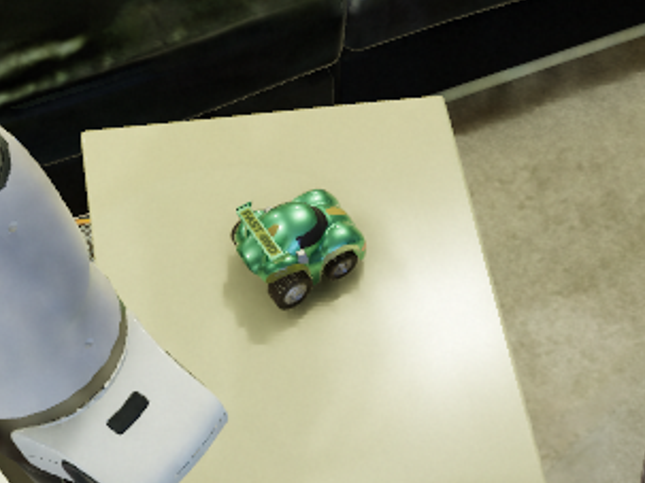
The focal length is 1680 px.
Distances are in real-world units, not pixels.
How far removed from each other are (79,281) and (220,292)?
397 millimetres

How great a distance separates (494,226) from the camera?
2.564 metres

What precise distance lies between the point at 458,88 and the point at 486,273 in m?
1.475

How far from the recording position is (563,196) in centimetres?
260.3

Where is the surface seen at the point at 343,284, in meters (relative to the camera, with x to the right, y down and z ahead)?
(0.014, 0.028, 1.104)

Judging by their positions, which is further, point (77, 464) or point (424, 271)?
point (424, 271)

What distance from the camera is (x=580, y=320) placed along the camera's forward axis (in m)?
2.466

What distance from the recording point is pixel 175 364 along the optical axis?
0.746 metres

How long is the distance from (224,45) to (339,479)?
131.5 centimetres

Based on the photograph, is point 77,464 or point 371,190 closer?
point 77,464

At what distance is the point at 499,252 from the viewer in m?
2.535

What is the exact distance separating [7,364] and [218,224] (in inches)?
17.47

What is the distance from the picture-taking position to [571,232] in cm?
256.1

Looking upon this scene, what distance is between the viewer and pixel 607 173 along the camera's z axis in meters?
2.634

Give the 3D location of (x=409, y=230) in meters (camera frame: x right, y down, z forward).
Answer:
(0.059, -0.007, 1.132)

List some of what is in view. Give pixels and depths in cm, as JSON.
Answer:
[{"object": "green toy car", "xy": [288, 256], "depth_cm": 106.0}]

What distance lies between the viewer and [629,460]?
2330 mm
